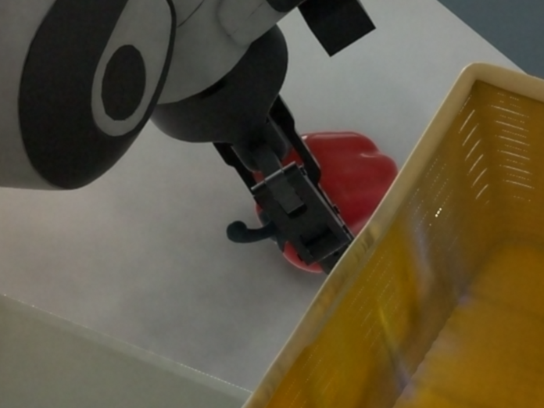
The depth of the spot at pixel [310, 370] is 1.11 m.
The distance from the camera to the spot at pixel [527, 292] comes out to 1.18 m.
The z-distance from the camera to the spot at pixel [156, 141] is 1.69 m.
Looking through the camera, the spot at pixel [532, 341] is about 1.17 m away.
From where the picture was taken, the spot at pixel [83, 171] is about 1.34 m away.
